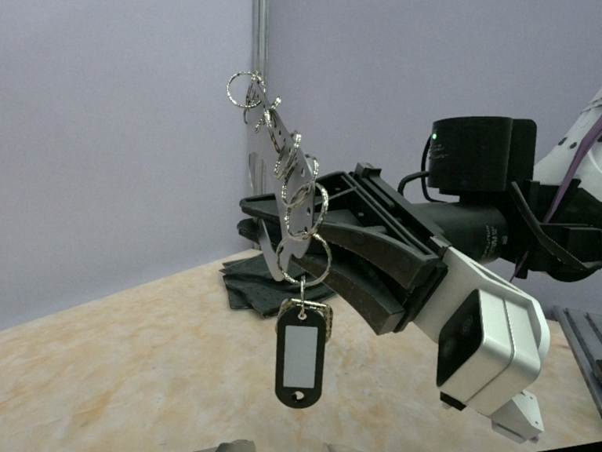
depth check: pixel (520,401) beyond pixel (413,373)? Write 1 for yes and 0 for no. 0
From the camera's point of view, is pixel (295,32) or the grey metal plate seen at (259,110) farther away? Farther: pixel (295,32)
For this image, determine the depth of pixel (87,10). The depth is 0.509 metres.
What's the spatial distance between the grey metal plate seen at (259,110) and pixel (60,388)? I get 0.372 metres.
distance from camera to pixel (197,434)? Estimated at 0.289 metres.
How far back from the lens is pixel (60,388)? Estimated at 0.336 metres.
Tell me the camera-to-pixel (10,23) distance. Somewhere near 0.433 metres.
